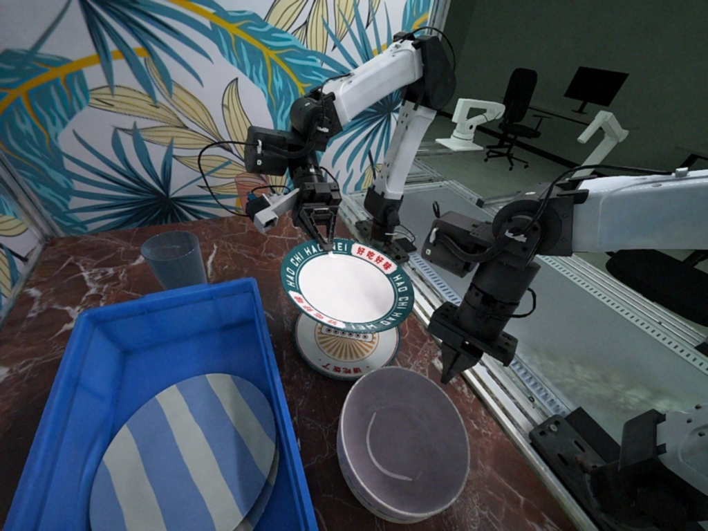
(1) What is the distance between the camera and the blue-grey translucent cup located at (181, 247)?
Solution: 49.8 centimeters
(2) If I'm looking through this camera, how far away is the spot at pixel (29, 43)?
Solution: 48.2 centimeters
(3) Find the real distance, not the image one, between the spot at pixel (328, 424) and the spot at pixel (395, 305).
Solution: 20.4 centimeters
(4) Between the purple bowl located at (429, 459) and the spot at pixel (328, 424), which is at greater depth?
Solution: the spot at pixel (328, 424)
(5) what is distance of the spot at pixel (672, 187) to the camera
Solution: 19.1 centimeters
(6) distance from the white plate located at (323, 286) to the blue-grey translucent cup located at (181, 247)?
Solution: 30.2 centimeters
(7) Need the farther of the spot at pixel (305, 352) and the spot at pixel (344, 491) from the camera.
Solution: the spot at pixel (305, 352)
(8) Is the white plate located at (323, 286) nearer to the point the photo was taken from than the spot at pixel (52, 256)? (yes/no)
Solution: yes
